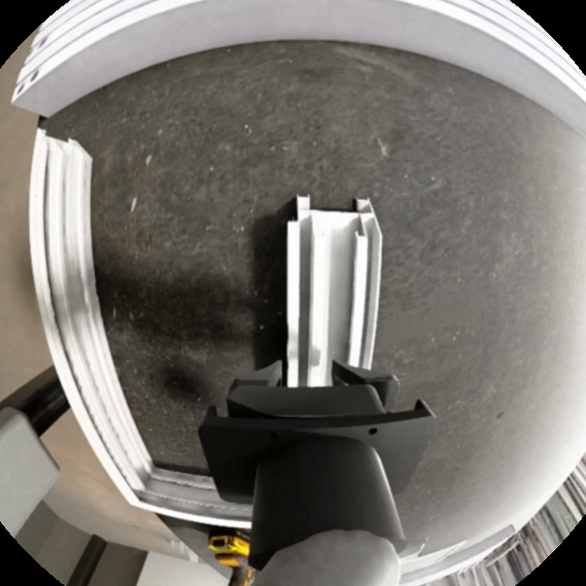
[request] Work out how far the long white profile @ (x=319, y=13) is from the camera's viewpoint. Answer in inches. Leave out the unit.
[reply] 5.1
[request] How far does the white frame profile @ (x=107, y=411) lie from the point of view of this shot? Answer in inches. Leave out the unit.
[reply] 9.2
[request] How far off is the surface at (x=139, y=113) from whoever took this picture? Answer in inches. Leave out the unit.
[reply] 7.3
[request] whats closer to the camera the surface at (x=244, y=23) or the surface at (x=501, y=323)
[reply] surface at (x=244, y=23)
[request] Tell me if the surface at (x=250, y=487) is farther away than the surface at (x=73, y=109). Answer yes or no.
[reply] No
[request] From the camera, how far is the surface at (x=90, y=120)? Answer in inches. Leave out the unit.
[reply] 7.1
